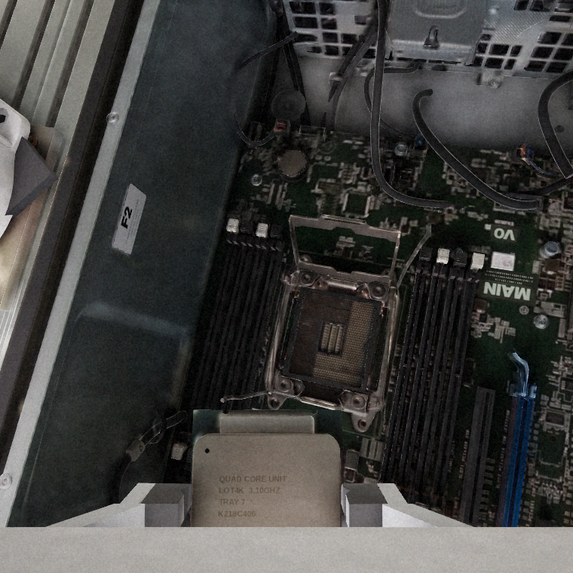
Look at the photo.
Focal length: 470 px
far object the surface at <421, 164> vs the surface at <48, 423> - The surface at <421, 164>.
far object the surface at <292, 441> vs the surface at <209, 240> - The surface at <209, 240>.
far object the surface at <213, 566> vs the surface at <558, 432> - The surface at <558, 432>.
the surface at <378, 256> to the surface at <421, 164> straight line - 7.0 cm.
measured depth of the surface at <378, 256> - 30.4 cm.
